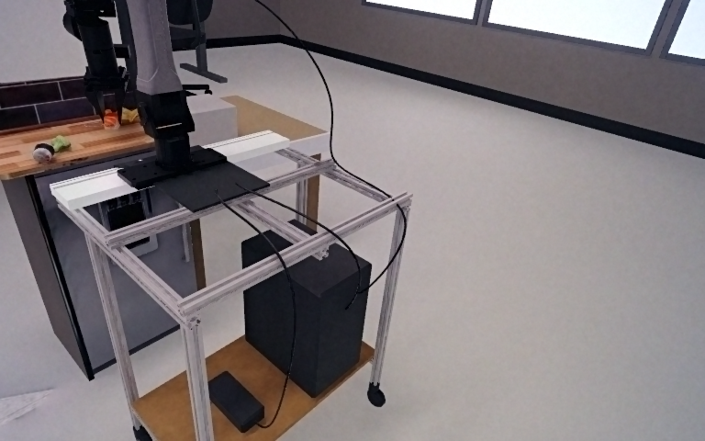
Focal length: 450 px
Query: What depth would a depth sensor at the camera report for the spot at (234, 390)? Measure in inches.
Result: It's 37.9in away.
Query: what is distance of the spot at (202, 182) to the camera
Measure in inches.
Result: About 33.4in.
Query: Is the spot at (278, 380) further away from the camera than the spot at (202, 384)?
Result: Yes.
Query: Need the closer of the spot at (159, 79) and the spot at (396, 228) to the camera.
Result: The spot at (159, 79), it seems.
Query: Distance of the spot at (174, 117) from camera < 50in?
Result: Yes.
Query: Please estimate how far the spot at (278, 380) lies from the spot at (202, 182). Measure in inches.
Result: Approximately 19.4in.
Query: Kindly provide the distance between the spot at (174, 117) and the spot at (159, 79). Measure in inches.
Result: approx 2.8in
